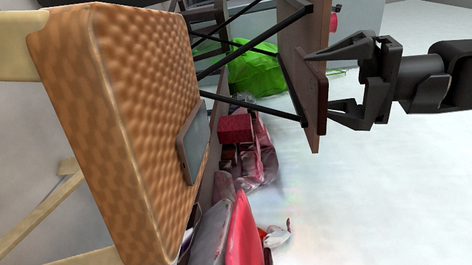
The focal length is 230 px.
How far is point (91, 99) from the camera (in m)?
0.17
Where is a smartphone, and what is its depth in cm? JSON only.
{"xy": [194, 139], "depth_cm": 34.8}
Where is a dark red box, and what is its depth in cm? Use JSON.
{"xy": [230, 125], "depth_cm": 91.8}
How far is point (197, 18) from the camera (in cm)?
128.8
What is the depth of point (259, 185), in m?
0.98
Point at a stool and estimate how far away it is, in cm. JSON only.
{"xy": [87, 68], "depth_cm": 16.6}
